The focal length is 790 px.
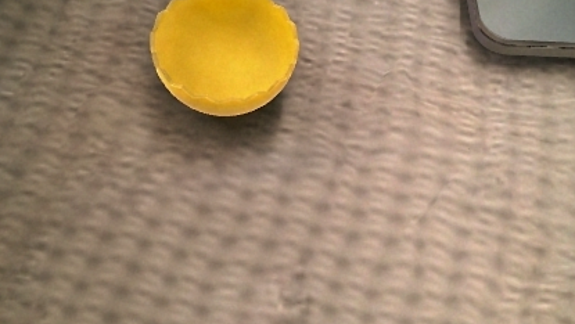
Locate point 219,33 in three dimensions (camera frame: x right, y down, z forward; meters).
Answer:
(-0.023, -0.043, 0.265)

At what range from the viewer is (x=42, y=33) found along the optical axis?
10.58 inches

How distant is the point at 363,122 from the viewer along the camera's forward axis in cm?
26.2

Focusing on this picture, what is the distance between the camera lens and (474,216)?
248mm

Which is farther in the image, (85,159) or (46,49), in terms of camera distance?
(46,49)

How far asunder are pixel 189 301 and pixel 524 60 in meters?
0.147

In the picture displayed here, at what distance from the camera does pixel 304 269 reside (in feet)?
0.768

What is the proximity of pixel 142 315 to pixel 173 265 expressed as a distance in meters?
0.017

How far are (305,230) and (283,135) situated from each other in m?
0.035

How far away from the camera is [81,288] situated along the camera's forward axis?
22.5cm

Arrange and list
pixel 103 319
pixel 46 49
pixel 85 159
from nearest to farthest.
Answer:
1. pixel 103 319
2. pixel 85 159
3. pixel 46 49

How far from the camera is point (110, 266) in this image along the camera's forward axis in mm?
229

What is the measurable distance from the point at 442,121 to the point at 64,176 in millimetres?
124

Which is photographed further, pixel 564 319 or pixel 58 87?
pixel 58 87

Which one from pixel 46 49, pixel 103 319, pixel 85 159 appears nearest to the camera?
pixel 103 319

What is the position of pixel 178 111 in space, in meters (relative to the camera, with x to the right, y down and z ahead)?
(-0.036, -0.017, 0.258)

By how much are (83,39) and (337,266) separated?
0.117 meters

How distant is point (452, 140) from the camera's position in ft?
0.857

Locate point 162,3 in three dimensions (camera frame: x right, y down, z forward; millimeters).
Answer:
(-45, -57, 280)

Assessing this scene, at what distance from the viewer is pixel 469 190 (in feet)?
0.828

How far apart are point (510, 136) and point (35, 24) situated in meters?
0.167

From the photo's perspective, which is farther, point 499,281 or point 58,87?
point 58,87

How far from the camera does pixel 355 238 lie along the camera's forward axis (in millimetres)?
240
